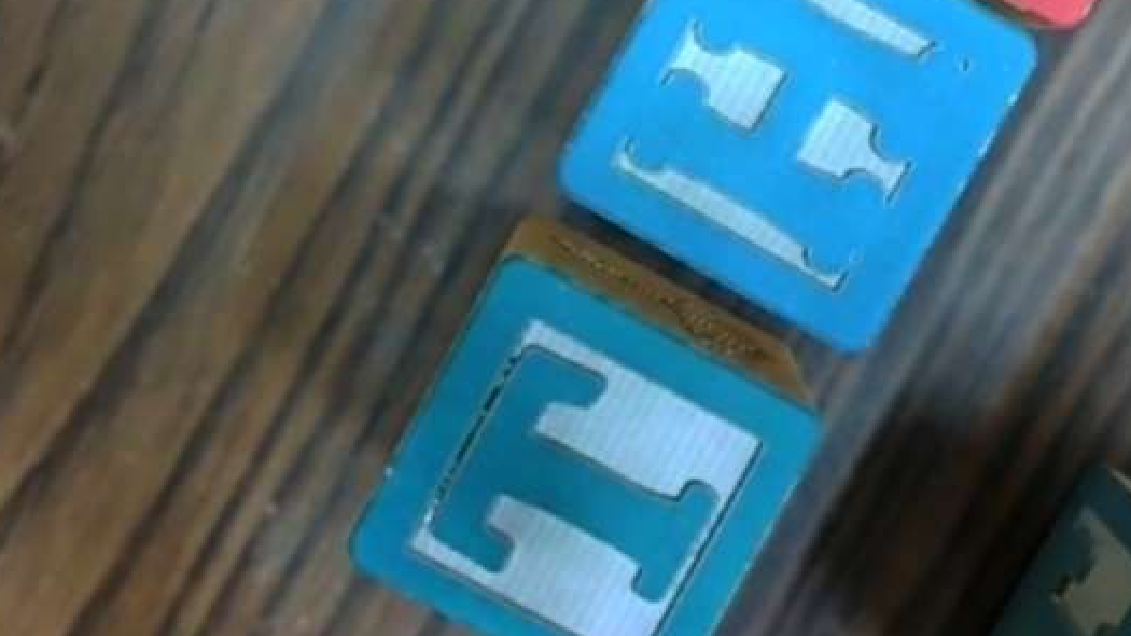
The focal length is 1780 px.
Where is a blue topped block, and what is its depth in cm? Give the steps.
Position in the image: (746, 117)
Opposite edges: (635, 20), (954, 202)
Size in pixels = √((954 - 635)² + (202 - 20)²) = 367 px
Physical size ≈ 3.0 cm
Distance = focal length · physical size / size in pixels = 1780 · 3.0 / 367 = 14.6 cm
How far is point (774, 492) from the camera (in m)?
0.147
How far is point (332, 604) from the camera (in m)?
0.179
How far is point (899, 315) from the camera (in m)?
0.177
